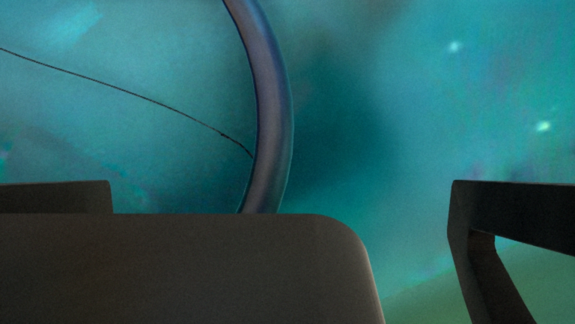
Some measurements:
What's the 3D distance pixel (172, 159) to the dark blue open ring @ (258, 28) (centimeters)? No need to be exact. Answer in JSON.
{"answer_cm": 8}
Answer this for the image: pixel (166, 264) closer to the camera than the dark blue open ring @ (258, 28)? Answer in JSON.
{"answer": true}
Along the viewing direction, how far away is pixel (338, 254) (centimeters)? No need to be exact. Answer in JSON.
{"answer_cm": 5}
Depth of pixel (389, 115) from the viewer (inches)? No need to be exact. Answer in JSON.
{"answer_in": 10}
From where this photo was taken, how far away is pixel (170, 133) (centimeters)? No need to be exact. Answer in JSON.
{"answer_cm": 25}
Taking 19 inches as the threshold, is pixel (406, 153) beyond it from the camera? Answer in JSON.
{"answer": false}
